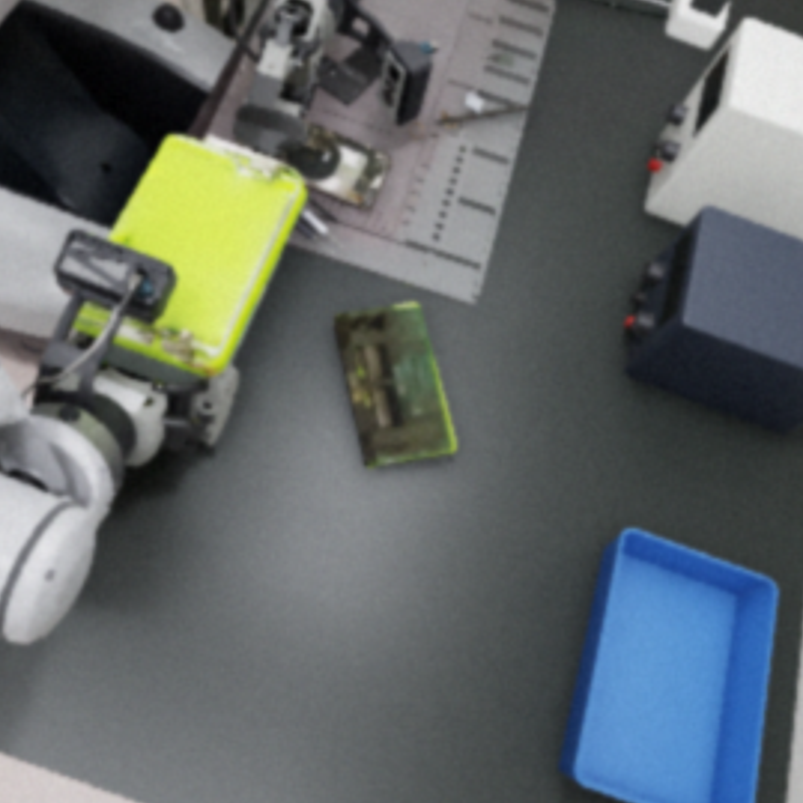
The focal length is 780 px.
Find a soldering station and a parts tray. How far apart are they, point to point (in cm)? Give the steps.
Soldering station: pixel (720, 326), depth ≈ 61.6 cm
Parts tray: pixel (673, 723), depth ≈ 59.9 cm
Gap in the image plane ≈ 30.9 cm
Depth gap = 61.6 - 59.9 = 1.7 cm
Distance = √(gap in the image plane² + depth gap²) = √(30.9² + 1.7²) = 30.9 cm
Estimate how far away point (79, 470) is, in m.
0.444
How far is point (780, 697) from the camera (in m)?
0.623
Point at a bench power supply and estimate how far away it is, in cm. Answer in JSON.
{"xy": [786, 135], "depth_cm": 65.2}
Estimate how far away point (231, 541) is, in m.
0.604
